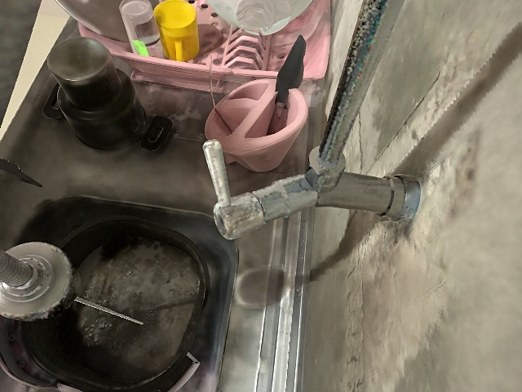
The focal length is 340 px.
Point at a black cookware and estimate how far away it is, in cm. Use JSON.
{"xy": [90, 104], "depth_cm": 52.1}
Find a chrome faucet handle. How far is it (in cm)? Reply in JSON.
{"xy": [245, 216], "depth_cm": 19.5}
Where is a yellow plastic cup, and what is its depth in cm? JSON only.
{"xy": [184, 22], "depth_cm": 61.2}
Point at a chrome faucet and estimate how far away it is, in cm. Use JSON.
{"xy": [294, 193], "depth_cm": 21.1}
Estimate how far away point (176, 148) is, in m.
0.61
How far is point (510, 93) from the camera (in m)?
0.16
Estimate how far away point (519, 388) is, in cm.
13.0
